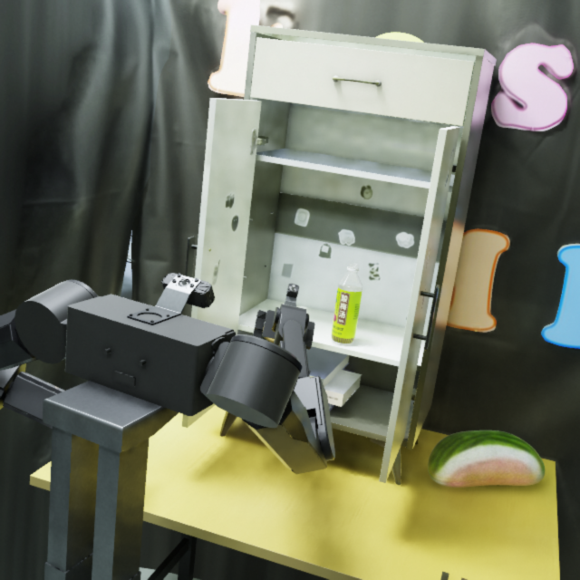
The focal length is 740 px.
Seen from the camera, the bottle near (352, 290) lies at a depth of 1.85 m.
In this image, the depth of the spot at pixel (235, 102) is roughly 1.67 m.
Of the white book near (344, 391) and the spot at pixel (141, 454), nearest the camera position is the spot at pixel (141, 454).
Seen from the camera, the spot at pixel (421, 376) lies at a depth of 1.80 m.
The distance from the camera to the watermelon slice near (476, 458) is 1.89 m.
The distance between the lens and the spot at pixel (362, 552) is 1.62 m.
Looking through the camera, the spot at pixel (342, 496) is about 1.83 m away.
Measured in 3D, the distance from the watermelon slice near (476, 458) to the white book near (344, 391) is 0.37 m.
